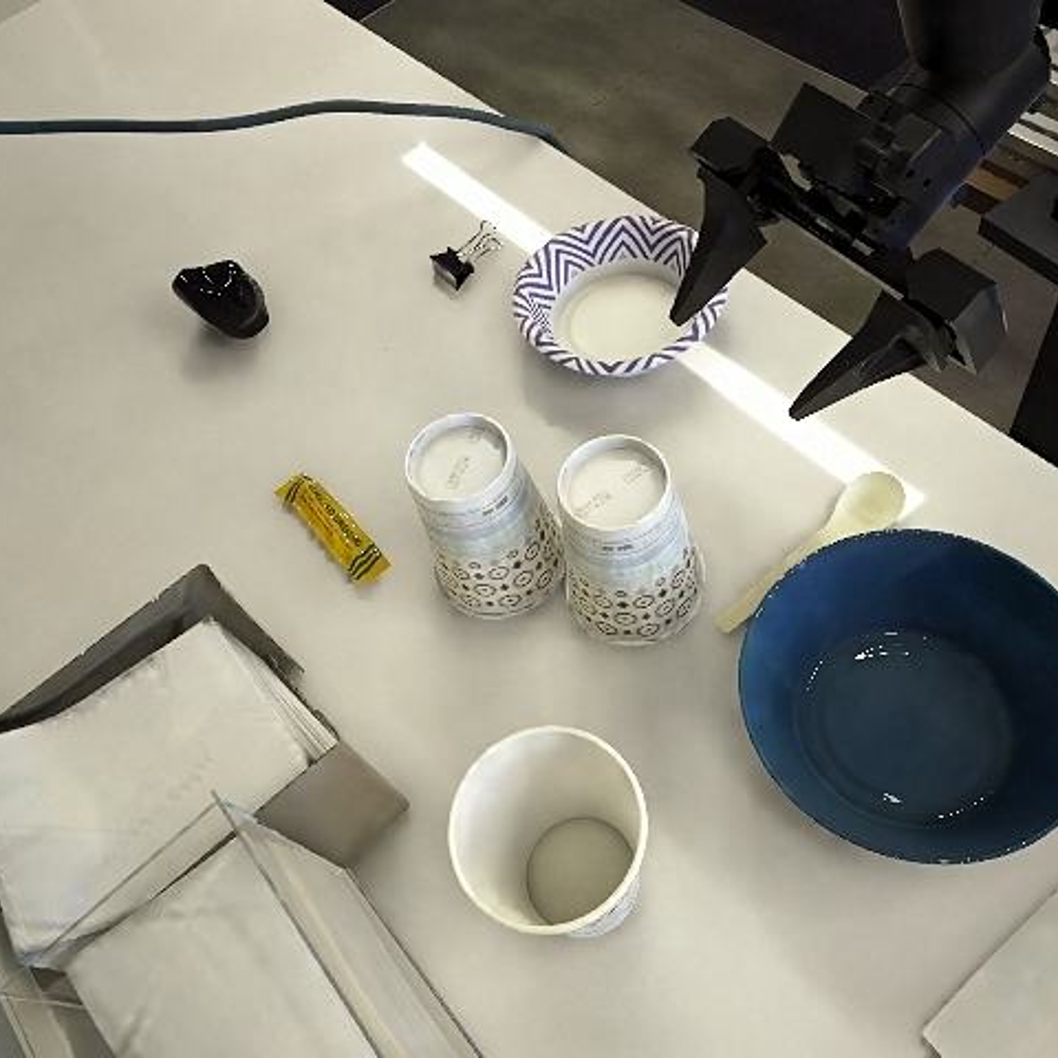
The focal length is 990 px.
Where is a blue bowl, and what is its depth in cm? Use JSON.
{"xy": [911, 695], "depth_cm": 54.9}
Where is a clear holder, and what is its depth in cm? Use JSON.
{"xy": [355, 962], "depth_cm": 42.5}
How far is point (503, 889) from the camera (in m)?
0.477
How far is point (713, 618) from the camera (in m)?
0.596
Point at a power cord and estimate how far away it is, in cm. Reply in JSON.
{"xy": [466, 113], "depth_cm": 80.9}
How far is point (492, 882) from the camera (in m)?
0.464
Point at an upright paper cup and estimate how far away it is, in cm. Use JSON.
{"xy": [547, 862], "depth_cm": 52.5}
